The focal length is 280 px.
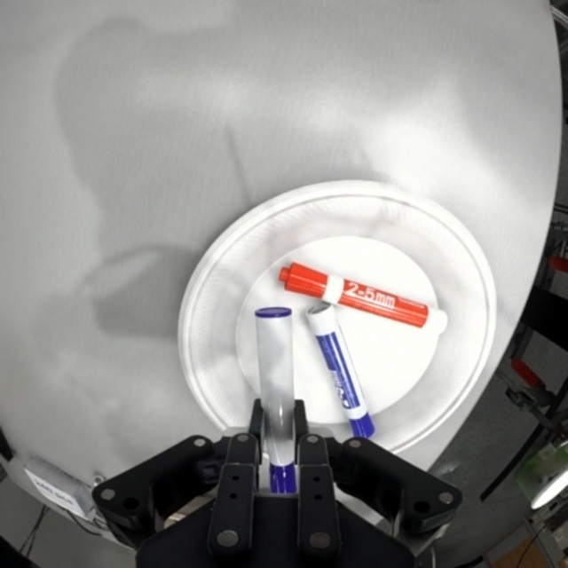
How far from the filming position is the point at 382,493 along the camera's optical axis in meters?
0.085

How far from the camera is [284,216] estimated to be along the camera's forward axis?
14.9cm

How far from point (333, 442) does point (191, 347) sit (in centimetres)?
10.6

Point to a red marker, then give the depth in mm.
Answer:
(396,307), 169 mm

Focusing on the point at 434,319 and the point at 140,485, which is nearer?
the point at 140,485

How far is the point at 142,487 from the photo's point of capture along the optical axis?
0.072 m

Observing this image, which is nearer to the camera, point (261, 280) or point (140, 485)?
point (140, 485)

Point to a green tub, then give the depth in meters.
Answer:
(531, 477), 0.231 meters

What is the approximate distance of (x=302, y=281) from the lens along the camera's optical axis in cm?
16.5

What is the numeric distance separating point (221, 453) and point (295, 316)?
10.5 cm

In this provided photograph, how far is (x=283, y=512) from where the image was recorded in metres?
0.071

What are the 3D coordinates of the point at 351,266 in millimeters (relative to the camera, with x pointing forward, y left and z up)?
(180, -44, 11)

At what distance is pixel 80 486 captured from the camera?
0.272 metres

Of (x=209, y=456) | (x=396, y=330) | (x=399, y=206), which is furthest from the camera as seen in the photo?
(x=396, y=330)

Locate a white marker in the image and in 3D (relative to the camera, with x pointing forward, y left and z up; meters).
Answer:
[277,411], at (0.137, 0.004, -0.067)

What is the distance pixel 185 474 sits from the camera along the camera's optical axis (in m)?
0.101

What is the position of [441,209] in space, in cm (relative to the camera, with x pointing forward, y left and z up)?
(14.0, -9.0, 4.2)

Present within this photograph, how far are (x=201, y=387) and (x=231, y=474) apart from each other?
0.107 meters

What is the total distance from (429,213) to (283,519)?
159 mm

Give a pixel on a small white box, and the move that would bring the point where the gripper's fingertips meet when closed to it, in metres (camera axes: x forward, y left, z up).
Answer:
(43,475), offset (0.099, 0.385, -0.230)

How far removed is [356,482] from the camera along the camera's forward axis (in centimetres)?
10.2
